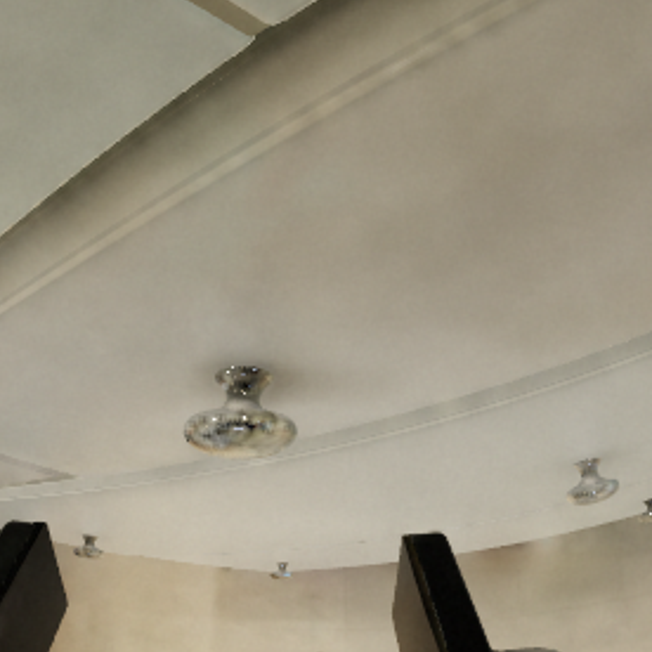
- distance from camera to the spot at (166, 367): 16.3 cm
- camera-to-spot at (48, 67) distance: 5.9 cm
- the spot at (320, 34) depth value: 7.4 cm
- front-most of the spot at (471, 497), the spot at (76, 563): The spot at (471, 497)
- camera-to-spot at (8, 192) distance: 8.0 cm
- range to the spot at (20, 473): 31.7 cm
